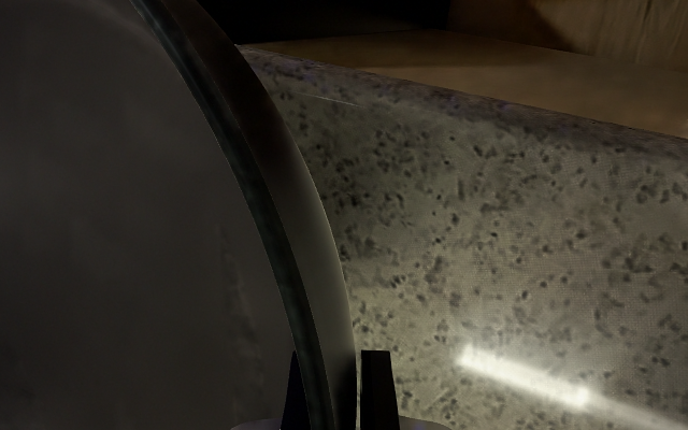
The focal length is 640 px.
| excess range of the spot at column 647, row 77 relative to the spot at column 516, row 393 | 18.5 inches. |
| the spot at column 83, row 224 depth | 8.2 inches. |
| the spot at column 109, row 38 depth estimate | 7.2 inches. |
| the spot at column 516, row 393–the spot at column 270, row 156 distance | 7.4 inches. |
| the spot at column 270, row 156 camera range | 4.8 inches. |
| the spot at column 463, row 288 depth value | 10.3 inches. |
